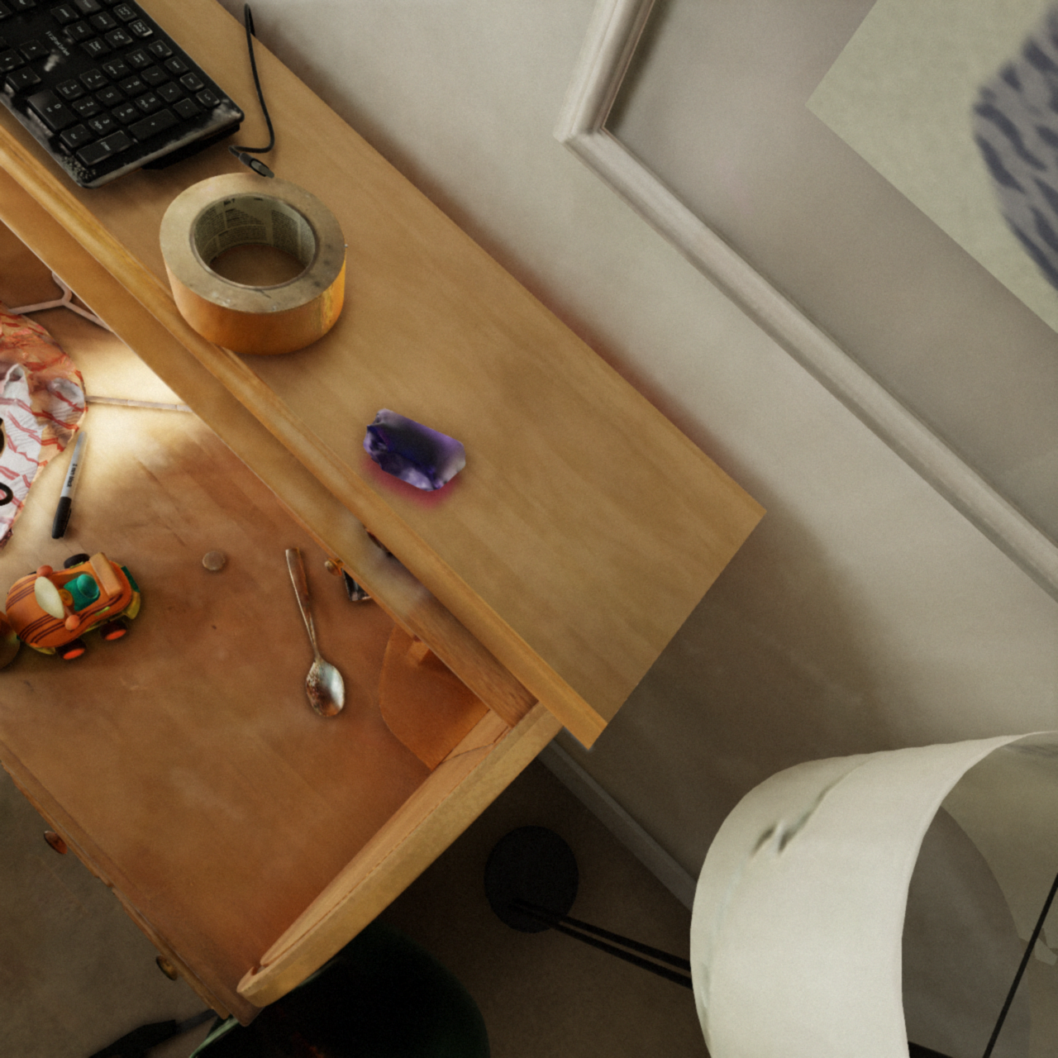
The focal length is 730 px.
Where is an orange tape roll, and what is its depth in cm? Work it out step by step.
Position in the image: (252, 315)
Edges: (163, 256), (344, 270)
Apparent size = sqrt((344 - 163)**2 + (270 - 256)**2) = 182 px
Real size ~ 11.2 cm
Depth = focal length * real size / apparent size = 730 * 11.2 / 182 = 44.9 cm
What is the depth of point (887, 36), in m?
0.340
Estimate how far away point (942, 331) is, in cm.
41.4
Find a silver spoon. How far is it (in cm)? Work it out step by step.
Position in the image: (326, 679)
Edges: (290, 549), (332, 715)
Apparent size = sqrt((332 - 290)**2 + (715 - 549)**2) = 171 px
Real size ~ 20.7 cm
Depth = focal length * real size / apparent size = 730 * 20.7 / 171 = 88.4 cm
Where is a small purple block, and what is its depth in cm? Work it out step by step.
Position in the image: (392, 431)
Edges: (366, 431), (457, 472)
Apparent size = sqrt((457 - 366)**2 + (472 - 431)**2) = 100 px
Real size ~ 6.6 cm
Depth = focal length * real size / apparent size = 730 * 6.6 / 100 = 48.2 cm
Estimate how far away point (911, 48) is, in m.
0.337
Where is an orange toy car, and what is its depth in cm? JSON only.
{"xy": [94, 602], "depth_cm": 77.0}
